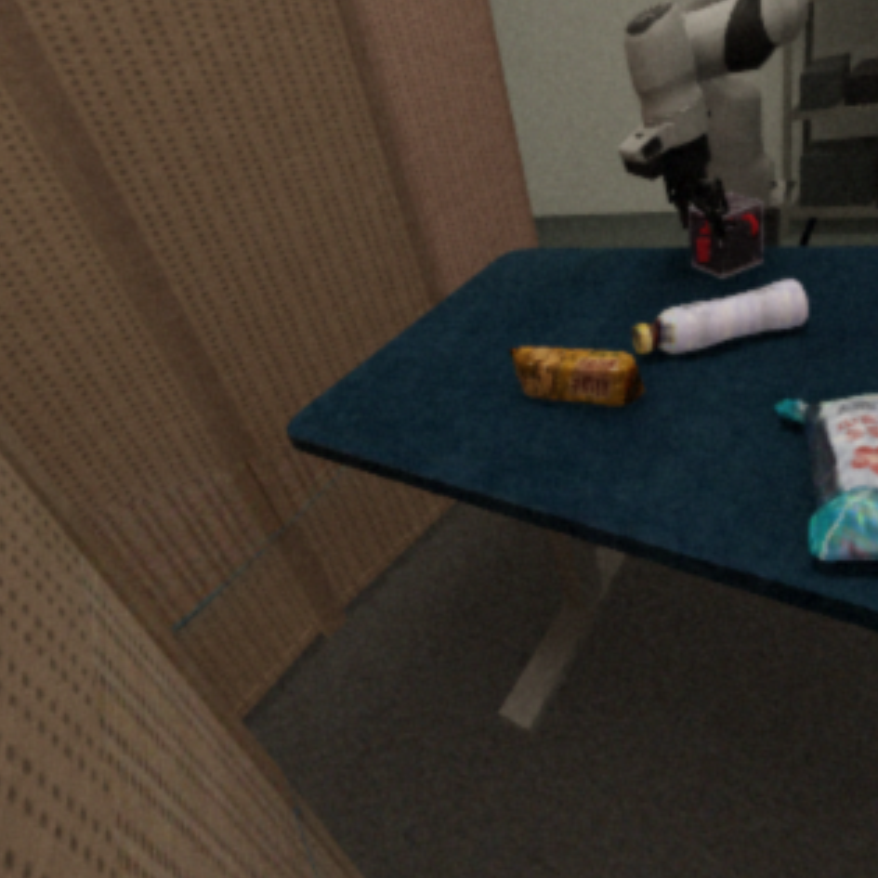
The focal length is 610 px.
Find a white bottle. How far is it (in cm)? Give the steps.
Position in the image: (712, 330)
Edges: (651, 337), (805, 299)
Size in pixels = √((805 - 651)² + (337 - 299)²) = 159 px
Actual size ≈ 20.0 cm
Depth = focal length × actual size / size in pixels = 610 × 20.0 / 159 = 76.7 cm
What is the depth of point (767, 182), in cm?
117.5
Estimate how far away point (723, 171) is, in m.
1.173
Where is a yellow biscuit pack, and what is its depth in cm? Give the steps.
Position in the image: (614, 369)
Edges: (515, 369), (640, 381)
Size in pixels = √((640 - 515)² + (381 - 369)²) = 126 px
Actual size ≈ 16.1 cm
Depth = focal length × actual size / size in pixels = 610 × 16.1 / 126 = 77.9 cm
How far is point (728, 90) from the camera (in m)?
1.098
